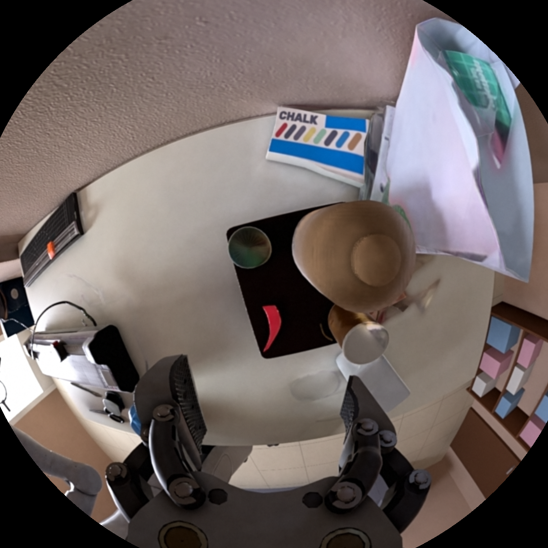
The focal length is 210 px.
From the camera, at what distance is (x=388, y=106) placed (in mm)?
201

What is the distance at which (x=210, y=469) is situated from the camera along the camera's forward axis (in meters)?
0.390

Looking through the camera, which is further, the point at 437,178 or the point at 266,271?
the point at 266,271

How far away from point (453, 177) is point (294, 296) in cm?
17.6

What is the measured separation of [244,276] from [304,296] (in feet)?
0.214

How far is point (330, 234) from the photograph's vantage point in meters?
0.096

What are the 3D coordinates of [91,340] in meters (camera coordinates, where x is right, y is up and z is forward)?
(-0.296, -0.108, 0.243)

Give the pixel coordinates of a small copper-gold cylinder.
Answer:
(355, 337)

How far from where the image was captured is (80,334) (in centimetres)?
25.8

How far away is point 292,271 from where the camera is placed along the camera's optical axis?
213 millimetres

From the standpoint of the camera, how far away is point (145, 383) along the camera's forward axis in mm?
67

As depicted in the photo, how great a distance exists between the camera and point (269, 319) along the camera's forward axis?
218 millimetres

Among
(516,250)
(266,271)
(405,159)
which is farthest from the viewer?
(266,271)

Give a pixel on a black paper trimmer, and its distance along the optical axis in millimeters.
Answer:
[38,261], 277 millimeters

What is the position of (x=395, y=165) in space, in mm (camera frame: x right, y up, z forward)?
(125, 112, 174)

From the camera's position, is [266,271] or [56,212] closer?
[266,271]

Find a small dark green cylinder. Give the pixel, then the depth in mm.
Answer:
(252, 244), 171 mm

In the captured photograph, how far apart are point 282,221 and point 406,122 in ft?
0.525

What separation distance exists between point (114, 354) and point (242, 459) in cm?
66.2

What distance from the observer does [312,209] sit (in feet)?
0.660
